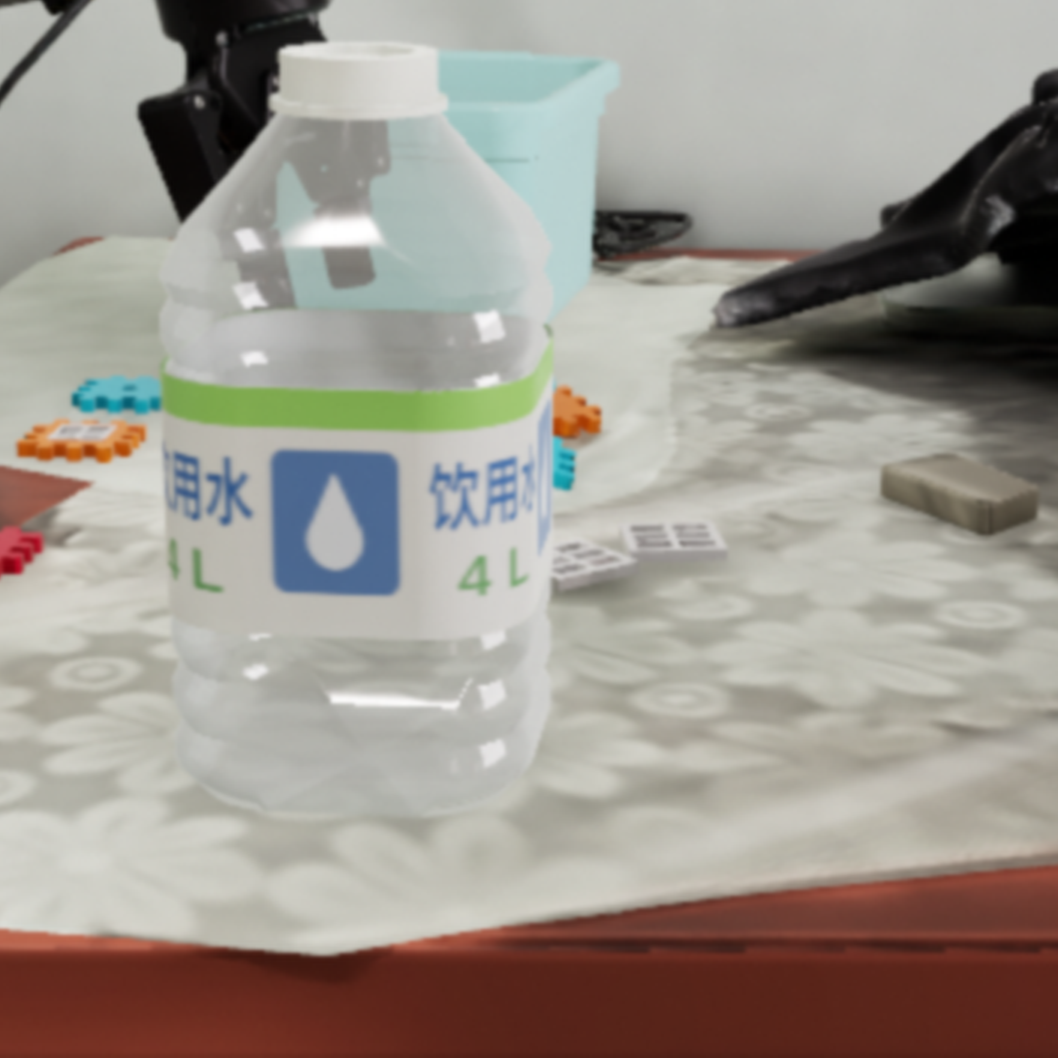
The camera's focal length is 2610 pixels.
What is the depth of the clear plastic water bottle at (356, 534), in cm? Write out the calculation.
Physical span ~ 19.3 cm
Edges: (356, 120), (356, 814)
Apparent span = 814 - 120 = 694 px
Depth = focal length * physical span / apparent span = 2610 * 19.3 / 694 = 72.6 cm
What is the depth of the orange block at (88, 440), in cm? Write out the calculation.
Physical span ~ 5.2 cm
Edges: (18, 440), (143, 440)
Apparent span = 143 - 18 = 125 px
Depth = focal length * physical span / apparent span = 2610 * 5.2 / 125 = 108.6 cm
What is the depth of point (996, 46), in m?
1.586
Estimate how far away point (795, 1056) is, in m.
0.670
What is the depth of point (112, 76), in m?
1.607
